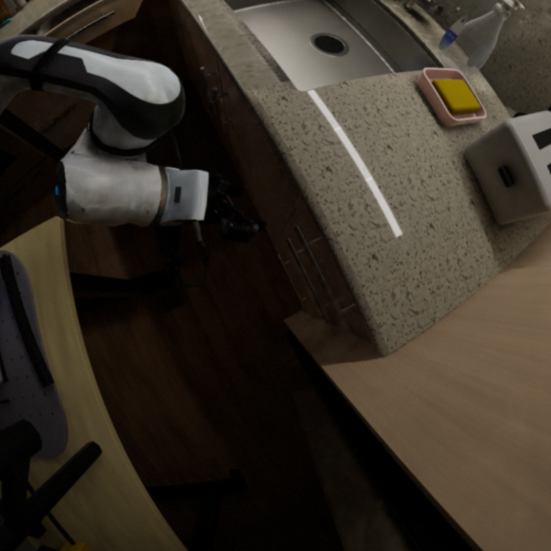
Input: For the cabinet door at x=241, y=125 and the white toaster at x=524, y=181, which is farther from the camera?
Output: The cabinet door
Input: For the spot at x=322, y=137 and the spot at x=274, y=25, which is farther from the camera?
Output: The spot at x=274, y=25
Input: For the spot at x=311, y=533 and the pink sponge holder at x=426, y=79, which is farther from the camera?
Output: The spot at x=311, y=533
